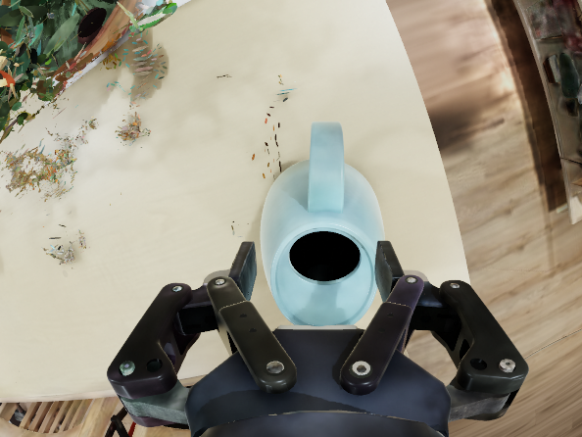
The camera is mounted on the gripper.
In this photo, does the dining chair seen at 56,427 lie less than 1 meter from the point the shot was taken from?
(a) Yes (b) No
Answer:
a
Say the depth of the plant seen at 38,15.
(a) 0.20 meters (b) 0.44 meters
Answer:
a
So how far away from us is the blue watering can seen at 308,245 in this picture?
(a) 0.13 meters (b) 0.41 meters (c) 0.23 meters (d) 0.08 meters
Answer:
b
